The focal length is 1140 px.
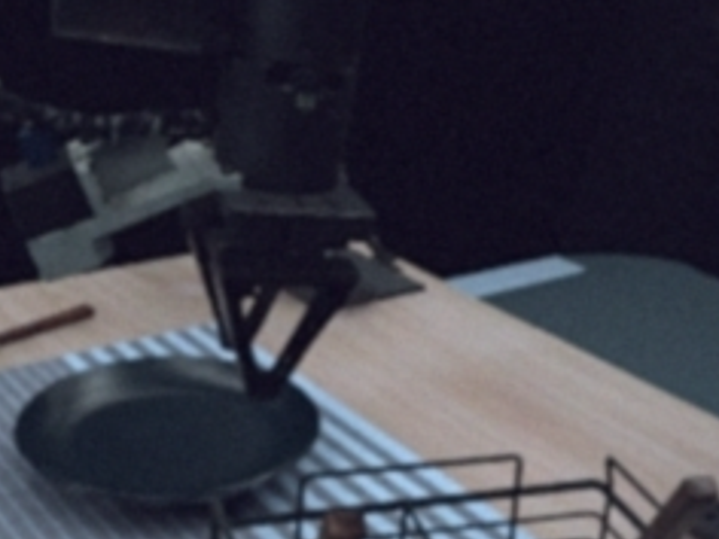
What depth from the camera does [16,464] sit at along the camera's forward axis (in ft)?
2.62

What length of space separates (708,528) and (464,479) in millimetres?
172

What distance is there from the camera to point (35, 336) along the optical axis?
99.8cm

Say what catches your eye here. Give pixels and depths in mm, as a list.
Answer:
- black plate [105, 412]: 852 mm
- wooden-handled utensil [668, 528]: 466 mm

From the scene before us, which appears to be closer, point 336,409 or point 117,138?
point 117,138

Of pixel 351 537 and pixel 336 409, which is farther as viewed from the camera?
pixel 336 409

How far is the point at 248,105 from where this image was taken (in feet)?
1.56

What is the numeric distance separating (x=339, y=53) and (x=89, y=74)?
5.683 feet

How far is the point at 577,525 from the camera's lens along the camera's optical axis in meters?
0.76

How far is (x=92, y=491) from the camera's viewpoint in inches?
28.30

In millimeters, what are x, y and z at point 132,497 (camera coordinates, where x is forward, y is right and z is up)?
(715, -140, -141)

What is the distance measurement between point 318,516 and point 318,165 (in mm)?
165

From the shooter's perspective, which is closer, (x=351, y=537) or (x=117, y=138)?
(x=351, y=537)

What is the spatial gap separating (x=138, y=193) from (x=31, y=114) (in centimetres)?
5.4

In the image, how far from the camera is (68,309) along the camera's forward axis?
1.06m

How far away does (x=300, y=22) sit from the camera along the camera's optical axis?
0.46m

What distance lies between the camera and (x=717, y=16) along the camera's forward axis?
57.6cm

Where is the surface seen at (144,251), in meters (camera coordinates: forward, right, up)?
(2.443, -0.454, 0.039)
